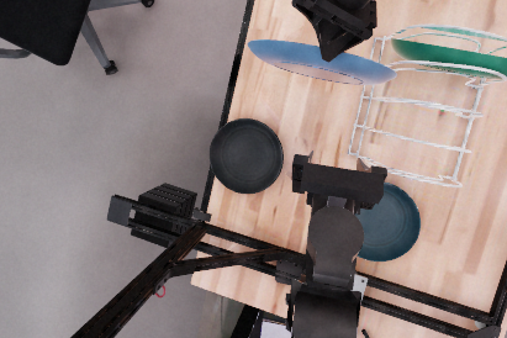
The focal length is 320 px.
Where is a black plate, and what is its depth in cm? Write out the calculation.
Position in the image: (251, 158)
Endpoints: (246, 118), (246, 193)
Apparent size = 193 − 118 = 75 px
True size ≈ 19.4 cm
Distance = focal length × true size ÷ apparent size = 320 × 19.4 ÷ 75 = 82.8 cm
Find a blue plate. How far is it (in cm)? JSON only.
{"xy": [304, 58], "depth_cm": 47.4}
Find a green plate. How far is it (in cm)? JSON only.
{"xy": [406, 53], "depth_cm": 60.0}
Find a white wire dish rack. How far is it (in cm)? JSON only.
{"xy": [478, 96], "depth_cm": 70.1}
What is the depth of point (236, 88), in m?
0.84
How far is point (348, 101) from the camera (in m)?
0.79
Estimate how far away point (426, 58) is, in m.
0.57
